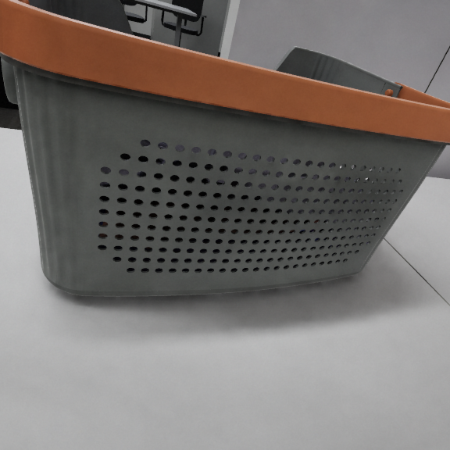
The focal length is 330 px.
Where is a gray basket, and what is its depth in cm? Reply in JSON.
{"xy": [173, 98], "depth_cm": 17.8}
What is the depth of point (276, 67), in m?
0.446
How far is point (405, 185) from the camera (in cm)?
29.5
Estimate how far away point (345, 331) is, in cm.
30.9
